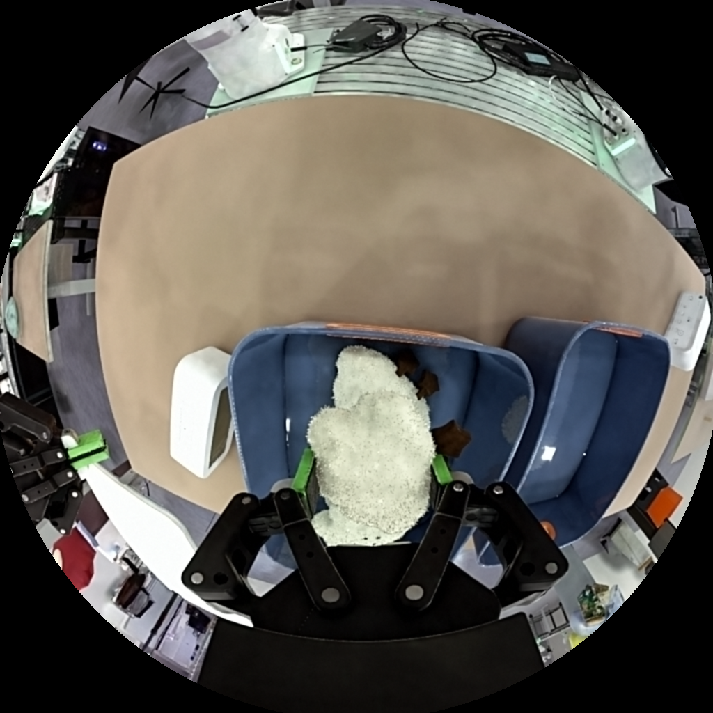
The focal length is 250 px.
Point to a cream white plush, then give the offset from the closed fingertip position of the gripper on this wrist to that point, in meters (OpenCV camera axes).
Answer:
[385,464], offset (0.004, -0.012, -0.042)

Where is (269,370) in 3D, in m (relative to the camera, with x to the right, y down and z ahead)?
(-0.073, 0.012, 0.203)

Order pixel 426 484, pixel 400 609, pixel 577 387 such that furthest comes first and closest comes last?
pixel 577 387 → pixel 426 484 → pixel 400 609

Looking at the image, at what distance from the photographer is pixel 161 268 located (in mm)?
224

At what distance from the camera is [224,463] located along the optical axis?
28.8cm

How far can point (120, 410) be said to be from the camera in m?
0.29

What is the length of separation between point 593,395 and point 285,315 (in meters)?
0.37

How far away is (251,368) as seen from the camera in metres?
0.17

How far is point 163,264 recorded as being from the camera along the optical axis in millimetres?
223

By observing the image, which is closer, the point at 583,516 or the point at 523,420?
the point at 523,420

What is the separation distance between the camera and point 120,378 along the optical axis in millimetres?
275

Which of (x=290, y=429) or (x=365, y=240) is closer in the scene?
(x=365, y=240)

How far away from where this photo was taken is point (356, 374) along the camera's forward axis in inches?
7.64

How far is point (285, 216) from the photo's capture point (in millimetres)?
203

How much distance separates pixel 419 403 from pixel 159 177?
1.346 feet

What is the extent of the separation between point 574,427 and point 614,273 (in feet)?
0.66

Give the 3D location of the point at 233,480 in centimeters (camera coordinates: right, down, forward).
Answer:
(-17.4, 17.6, 29.6)

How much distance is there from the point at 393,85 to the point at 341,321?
0.45 metres
